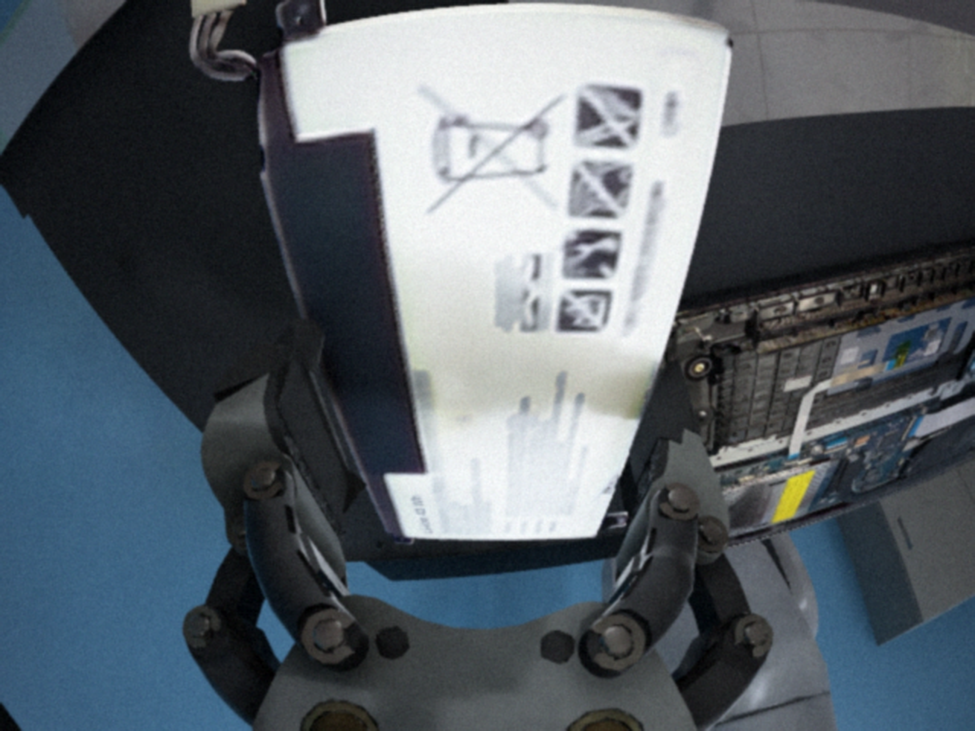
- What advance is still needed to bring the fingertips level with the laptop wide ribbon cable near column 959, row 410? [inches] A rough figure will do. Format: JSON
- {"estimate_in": 1}
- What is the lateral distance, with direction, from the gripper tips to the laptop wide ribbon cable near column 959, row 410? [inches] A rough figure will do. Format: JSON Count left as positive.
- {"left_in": -13}
